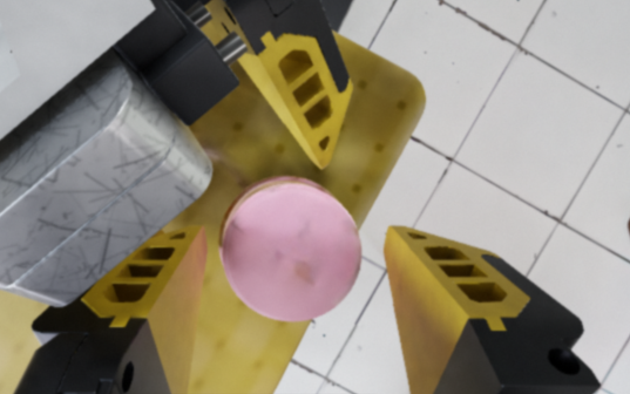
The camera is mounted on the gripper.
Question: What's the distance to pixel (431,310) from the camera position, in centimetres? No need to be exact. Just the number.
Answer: 12

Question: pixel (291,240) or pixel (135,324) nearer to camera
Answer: pixel (135,324)

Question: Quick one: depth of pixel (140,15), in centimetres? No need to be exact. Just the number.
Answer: 6

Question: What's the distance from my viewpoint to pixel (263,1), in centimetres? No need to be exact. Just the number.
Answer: 12

